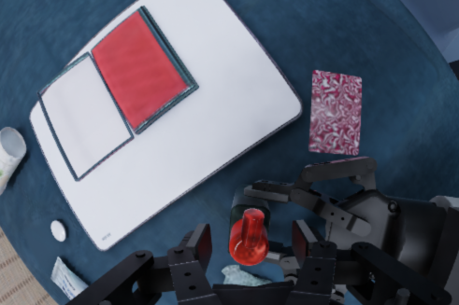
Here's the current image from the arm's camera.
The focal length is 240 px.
1. Move the end effector until it points at the flat case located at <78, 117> — how far in each direction, sideways and vertical? No need to be exact.
The offset is 19 centimetres to the left and 9 centimetres up.
2. What is the fingertip distance to the white paper cup located at <7, 157>? No need to be exact.
About 32 centimetres straight-line.
3. does the pink card fall within 30 centimetres of gripper tips
Reply YES or NO.
YES
4. how far should the hand go to the side and up or down to be in front of the whiteboard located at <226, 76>
No need to be exact.
Move 2 centimetres to the left and 12 centimetres up.
